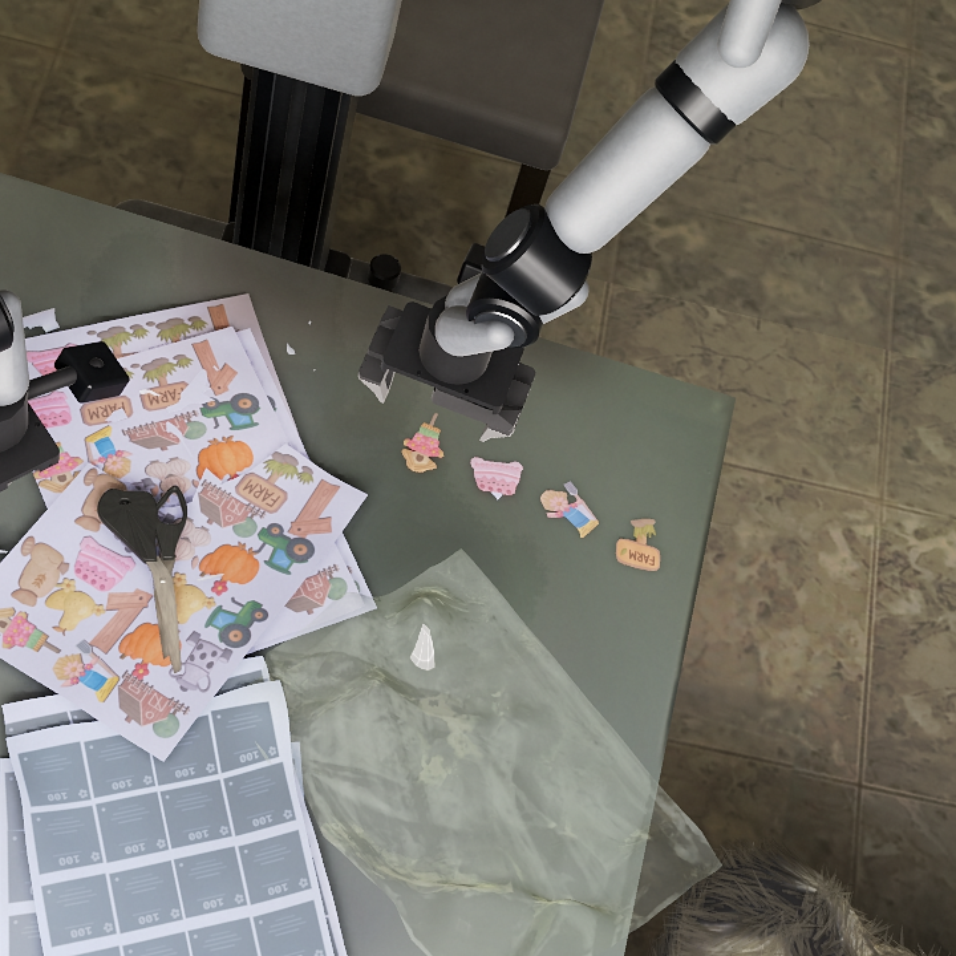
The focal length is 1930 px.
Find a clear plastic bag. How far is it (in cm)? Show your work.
Position in the image: (404, 757)
Edges: (324, 610), (609, 948)
Size in the image = √((609 − 324)² + (948 − 610)²) = 442 px
True size ≈ 35.7 cm
Depth = focal length × true size ÷ size in the image = 1930 × 35.7 ÷ 442 = 155.9 cm
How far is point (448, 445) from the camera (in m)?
1.71
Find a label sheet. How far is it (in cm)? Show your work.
Position in the image: (183, 867)
Edges: (30, 869), (302, 818)
Size in the image = √((302 − 30)² + (869 − 818)²) = 277 px
True size ≈ 20.7 cm
Depth = focal length × true size ÷ size in the image = 1930 × 20.7 ÷ 277 = 144.2 cm
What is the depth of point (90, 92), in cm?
275.1
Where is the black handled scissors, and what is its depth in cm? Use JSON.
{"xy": [144, 515], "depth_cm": 159.5}
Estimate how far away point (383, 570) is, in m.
1.64
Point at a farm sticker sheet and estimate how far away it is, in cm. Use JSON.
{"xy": [93, 644], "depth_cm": 154.3}
